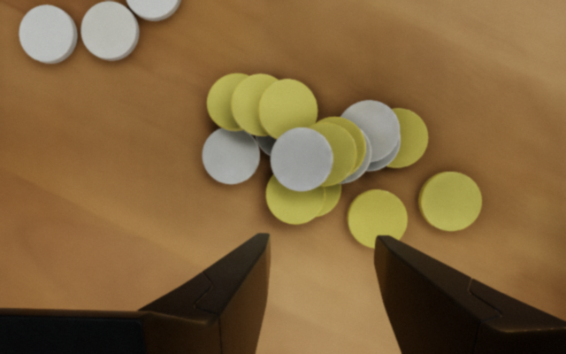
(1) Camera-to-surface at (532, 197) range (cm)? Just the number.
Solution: 15.6
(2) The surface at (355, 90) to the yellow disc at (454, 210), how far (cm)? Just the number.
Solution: 7.4
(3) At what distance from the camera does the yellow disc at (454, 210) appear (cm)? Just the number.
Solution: 15.4
